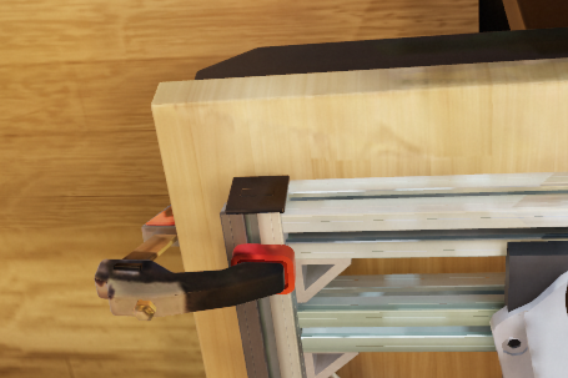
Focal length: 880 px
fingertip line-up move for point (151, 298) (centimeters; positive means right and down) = [-5, 31]
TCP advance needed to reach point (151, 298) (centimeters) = 32
